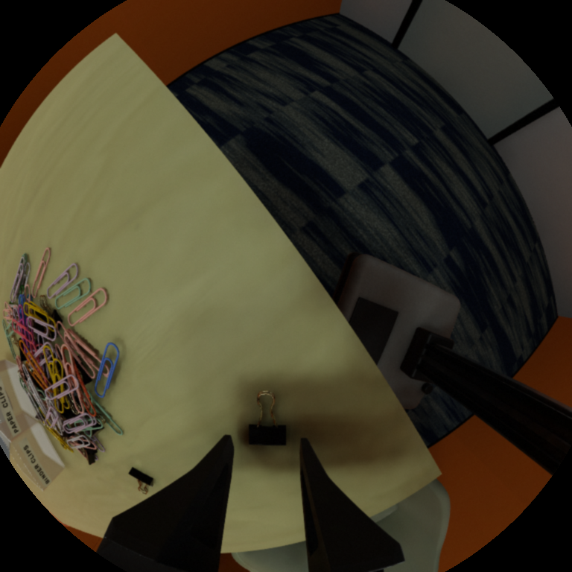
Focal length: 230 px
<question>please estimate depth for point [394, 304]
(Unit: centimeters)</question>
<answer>The distance between the lens and point [394, 304] is 65.4 centimeters.</answer>
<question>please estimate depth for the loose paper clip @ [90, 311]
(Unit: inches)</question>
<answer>The distance between the lens and the loose paper clip @ [90, 311] is 4.0 inches.</answer>
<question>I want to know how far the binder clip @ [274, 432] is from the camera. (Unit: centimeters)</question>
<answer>From where the picture was taken, the binder clip @ [274, 432] is about 10.3 centimeters away.</answer>
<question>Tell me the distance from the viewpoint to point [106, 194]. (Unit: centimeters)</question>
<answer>Point [106, 194] appears at a camera distance of 10.0 centimeters.</answer>
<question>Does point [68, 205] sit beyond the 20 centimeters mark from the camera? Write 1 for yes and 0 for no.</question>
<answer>0</answer>
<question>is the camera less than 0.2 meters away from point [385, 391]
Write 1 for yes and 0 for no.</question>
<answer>1</answer>
